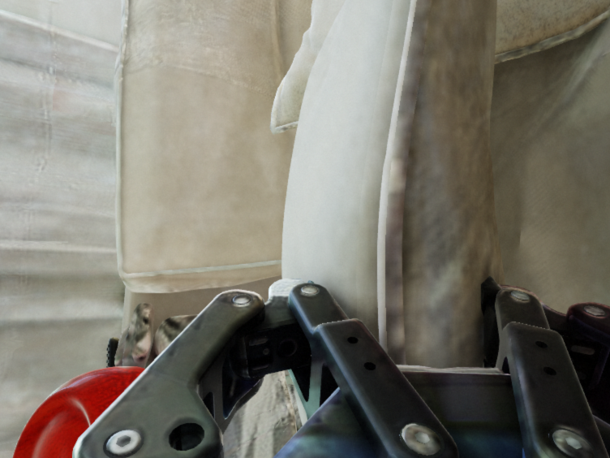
* **camera-to-pixel (181, 394) distance:** 8.6 cm
* **camera-to-pixel (324, 400) distance:** 10.3 cm
* **camera-to-pixel (205, 392) distance:** 9.5 cm
* **camera-to-pixel (319, 67) distance:** 25.0 cm
